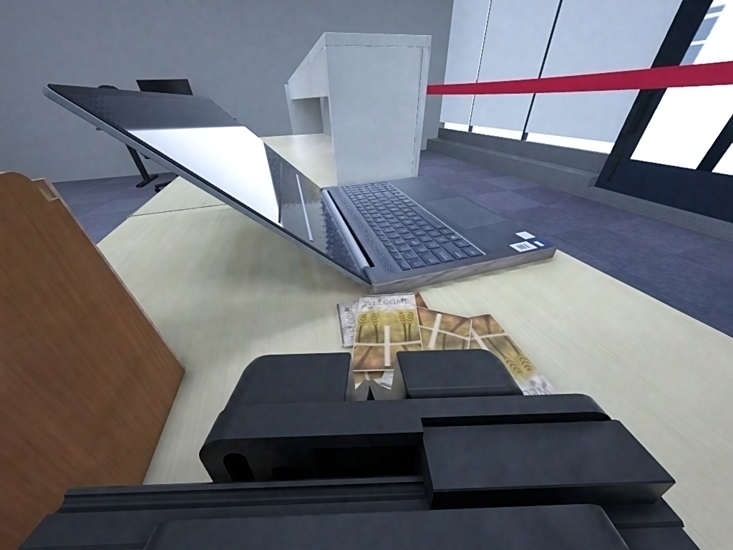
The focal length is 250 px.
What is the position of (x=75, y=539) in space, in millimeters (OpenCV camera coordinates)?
(-35, 32, 31)

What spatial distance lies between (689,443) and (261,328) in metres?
0.295

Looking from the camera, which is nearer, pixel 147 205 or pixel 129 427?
pixel 129 427

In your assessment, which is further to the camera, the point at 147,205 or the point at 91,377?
the point at 147,205

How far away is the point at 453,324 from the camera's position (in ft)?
0.701

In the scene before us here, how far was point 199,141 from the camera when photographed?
0.695 ft

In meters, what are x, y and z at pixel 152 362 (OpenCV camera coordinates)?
(-0.134, 0.055, 0.159)

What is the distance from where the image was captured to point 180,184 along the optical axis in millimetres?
650

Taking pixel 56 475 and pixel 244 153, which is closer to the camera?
pixel 56 475

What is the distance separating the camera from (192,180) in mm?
157

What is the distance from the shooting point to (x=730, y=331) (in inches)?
45.49

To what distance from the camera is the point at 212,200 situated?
531mm

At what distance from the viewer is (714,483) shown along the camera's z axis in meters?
0.129

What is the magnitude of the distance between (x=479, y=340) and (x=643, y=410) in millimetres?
100

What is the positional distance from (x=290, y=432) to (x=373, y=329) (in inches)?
7.17

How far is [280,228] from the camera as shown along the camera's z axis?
0.632ft

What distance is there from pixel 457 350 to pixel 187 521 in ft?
0.145

